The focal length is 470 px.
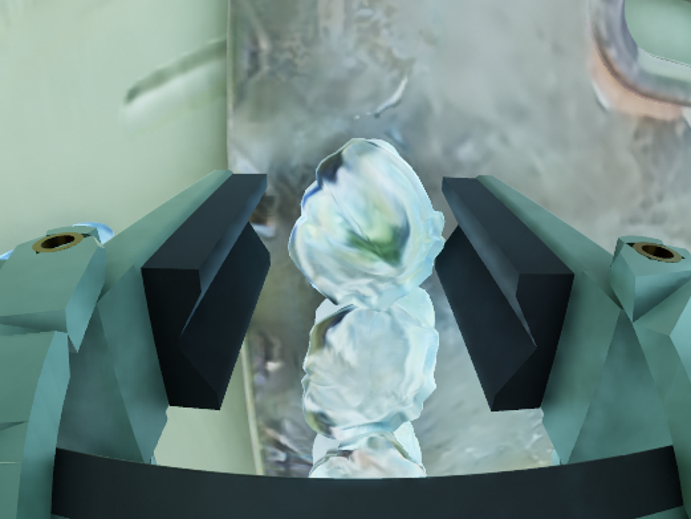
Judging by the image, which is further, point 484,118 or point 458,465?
point 458,465

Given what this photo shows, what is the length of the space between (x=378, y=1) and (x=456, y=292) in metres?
0.07

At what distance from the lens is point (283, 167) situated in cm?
11.4

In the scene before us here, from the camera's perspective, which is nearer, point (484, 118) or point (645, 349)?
point (645, 349)

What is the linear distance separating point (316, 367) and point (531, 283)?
6.7cm

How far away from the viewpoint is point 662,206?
0.381 feet

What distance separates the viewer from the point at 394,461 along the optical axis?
0.398ft

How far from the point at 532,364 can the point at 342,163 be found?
0.185ft

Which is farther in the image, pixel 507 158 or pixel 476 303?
pixel 507 158

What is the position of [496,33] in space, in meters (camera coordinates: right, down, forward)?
(0.036, -0.055, 0.101)

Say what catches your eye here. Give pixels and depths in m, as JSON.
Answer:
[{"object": "dumpling", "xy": [356, 219], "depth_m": 0.094}]

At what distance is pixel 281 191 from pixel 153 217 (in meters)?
0.05

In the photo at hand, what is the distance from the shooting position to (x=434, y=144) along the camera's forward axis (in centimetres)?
11.1

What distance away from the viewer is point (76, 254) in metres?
0.04

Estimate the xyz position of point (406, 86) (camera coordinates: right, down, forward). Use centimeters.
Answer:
(1.4, -4.1, 10.7)

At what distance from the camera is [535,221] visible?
0.226ft

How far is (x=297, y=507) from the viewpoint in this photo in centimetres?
2.3

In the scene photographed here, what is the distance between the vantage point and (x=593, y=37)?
0.328 ft
